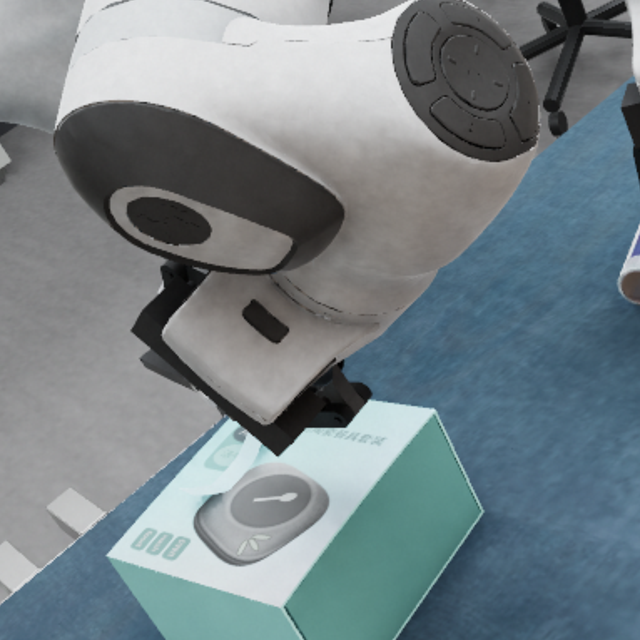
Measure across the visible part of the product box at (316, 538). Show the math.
Physical size ≈ 18.6 cm
Edges: (195, 454), (416, 608)
Apparent size = √((416 - 195)² + (608 - 454)²) = 269 px
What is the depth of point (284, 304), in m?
0.564
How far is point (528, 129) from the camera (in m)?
0.487
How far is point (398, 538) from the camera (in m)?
0.789
